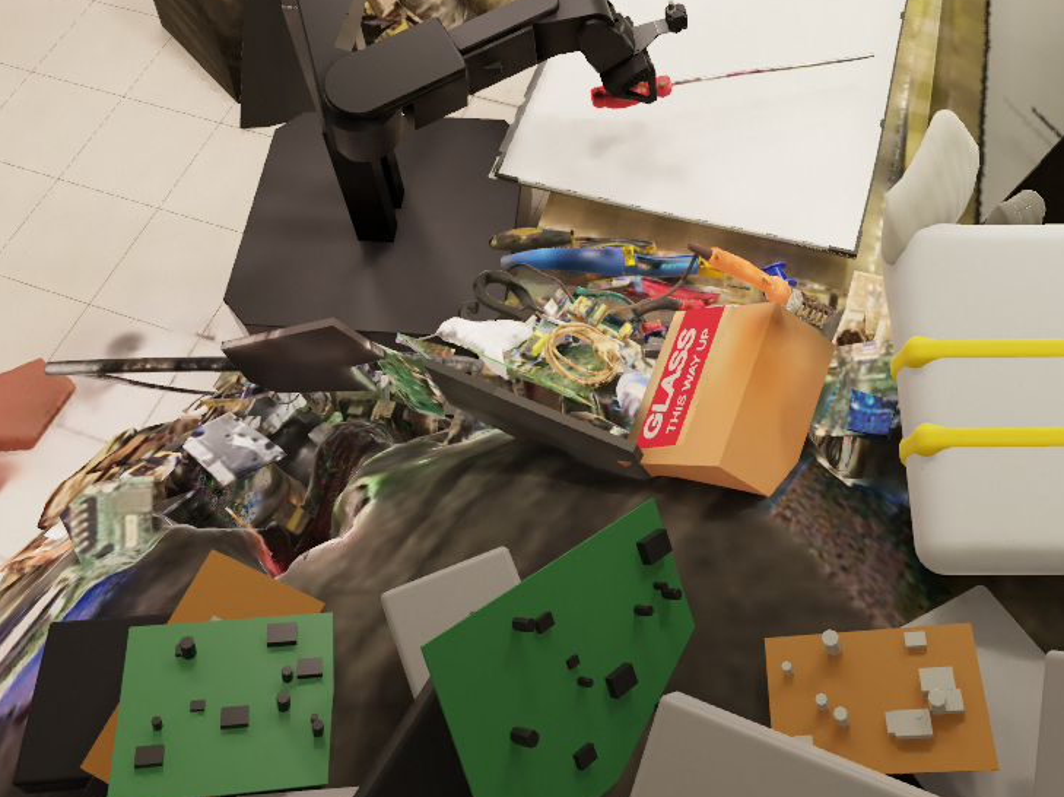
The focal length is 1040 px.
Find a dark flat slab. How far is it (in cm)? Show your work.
Position in the image: (332, 348)
Opposite edges: (227, 357), (386, 353)
Span in the image = sqrt((386 - 227)^2 + (357 - 353)^2) = 159 px
Physical span ≈ 18.7 cm
Depth = focal length * physical span / span in the image = 1040 * 18.7 / 159 = 122.3 cm
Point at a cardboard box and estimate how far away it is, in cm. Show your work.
Position in the image: (731, 409)
Opposite edges: (702, 481), (761, 303)
Span in the image = sqrt((761 - 702)^2 + (481 - 303)^2) = 188 px
Physical span ≈ 17.9 cm
Depth = focal length * physical span / span in the image = 1040 * 17.9 / 188 = 99.0 cm
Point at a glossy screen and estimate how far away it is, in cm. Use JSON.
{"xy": [1010, 29], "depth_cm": 133.5}
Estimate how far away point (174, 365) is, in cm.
141.6
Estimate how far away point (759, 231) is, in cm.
140.9
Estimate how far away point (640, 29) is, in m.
1.383
